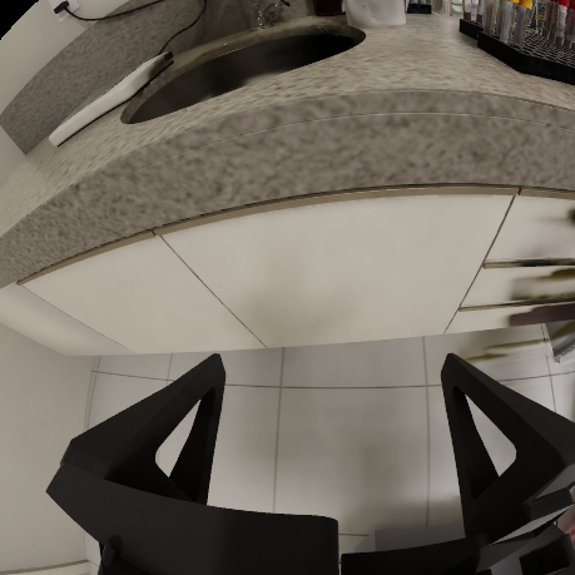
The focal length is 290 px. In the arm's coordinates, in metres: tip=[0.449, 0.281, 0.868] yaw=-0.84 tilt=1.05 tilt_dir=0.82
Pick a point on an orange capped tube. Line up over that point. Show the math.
Orange capped tube: at (504, 38)
Spot straight below the gripper: (366, 432)
Gap right in the image ≈ 0.190 m
Gap up in the image ≈ 0.298 m
Image right, in the arm's axes = (cos(yaw), sin(yaw)) = (cos(-0.84), sin(-0.84)) = (0.667, -0.745)
Image up, in the arm's axes = (-sin(yaw), cos(yaw)) = (0.745, 0.667)
Move = gap right * image right + gap up * image up = 0.190 * (0.667, -0.745) + 0.298 * (0.745, 0.667) = (0.349, 0.057) m
New position = tip + move = (0.449, 0.281) + (0.349, 0.057) = (0.798, 0.338) m
Length of the move = sqrt(0.349^2 + 0.057^2) = 0.354 m
Lined up to begin with (within 0.02 m)? 0.354 >= 0.02, so no
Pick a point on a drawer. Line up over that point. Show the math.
Drawer: at (492, 278)
Spot straight below the gripper: (366, 432)
Gap right in the image ≈ 0.219 m
Gap up in the image ≈ 0.189 m
Image right, in the arm's axes = (cos(yaw), sin(yaw)) = (cos(-0.84), sin(-0.84)) = (0.667, -0.745)
Image up, in the arm's axes = (-sin(yaw), cos(yaw)) = (0.745, 0.667)
Move = gap right * image right + gap up * image up = 0.219 * (0.667, -0.745) + 0.189 * (0.745, 0.667) = (0.287, -0.037) m
New position = tip + move = (0.449, 0.281) + (0.287, -0.037) = (0.736, 0.244) m
Length of the move = sqrt(0.287^2 + (-0.037)^2) = 0.289 m
Lined up to begin with (within 0.02 m)? 0.289 >= 0.02, so no
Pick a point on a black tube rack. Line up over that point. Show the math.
Black tube rack: at (539, 64)
Spot straight below the gripper: (366, 432)
Gap right in the image ≈ 0.213 m
Gap up in the image ≈ 0.256 m
Image right, in the arm's axes = (cos(yaw), sin(yaw)) = (cos(-0.84), sin(-0.84)) = (0.667, -0.745)
Image up, in the arm's axes = (-sin(yaw), cos(yaw)) = (0.745, 0.667)
Move = gap right * image right + gap up * image up = 0.213 * (0.667, -0.745) + 0.256 * (0.745, 0.667) = (0.333, 0.012) m
New position = tip + move = (0.449, 0.281) + (0.333, 0.012) = (0.782, 0.293) m
Length of the move = sqrt(0.333^2 + 0.012^2) = 0.333 m
Lined up to begin with (within 0.02 m)? 0.333 >= 0.02, so no
